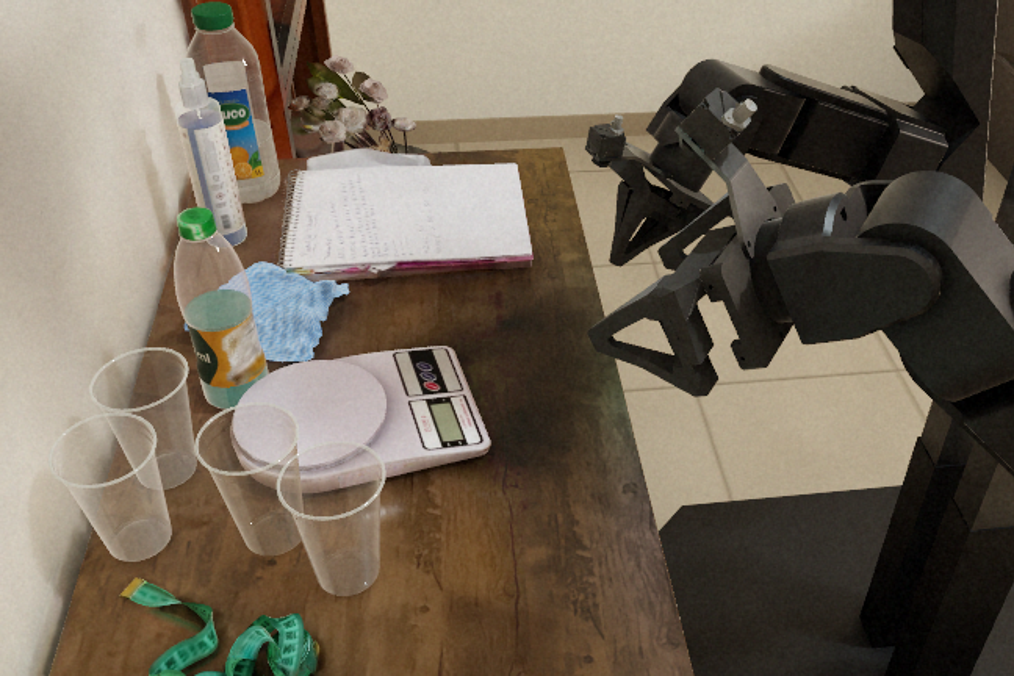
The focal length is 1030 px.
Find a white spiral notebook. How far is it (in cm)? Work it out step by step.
Pixel: (365, 190)
Edges: (283, 218), (524, 202)
Size in pixels = √((524 - 283)² + (218 - 202)²) = 242 px
True size ≈ 28.3 cm
Depth = focal length · true size / size in pixels = 1030 · 28.3 / 242 = 120.5 cm
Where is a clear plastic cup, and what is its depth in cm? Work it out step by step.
Pixel: (327, 482)
Edges: (330, 441), (330, 593)
Size in pixels = 593 - 441 = 152 px
True size ≈ 12.4 cm
Depth = focal length · true size / size in pixels = 1030 · 12.4 / 152 = 84.0 cm
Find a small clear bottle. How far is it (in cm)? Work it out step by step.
Pixel: (216, 304)
Edges: (187, 327), (251, 309)
Size in pixels = √((251 - 187)² + (327 - 309)²) = 66 px
True size ≈ 5.7 cm
Depth = focal length · true size / size in pixels = 1030 · 5.7 / 66 = 89.0 cm
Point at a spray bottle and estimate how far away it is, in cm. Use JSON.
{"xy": [215, 154], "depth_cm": 112.1}
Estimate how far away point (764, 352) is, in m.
0.549
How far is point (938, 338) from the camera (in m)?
0.511
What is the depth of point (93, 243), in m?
0.970
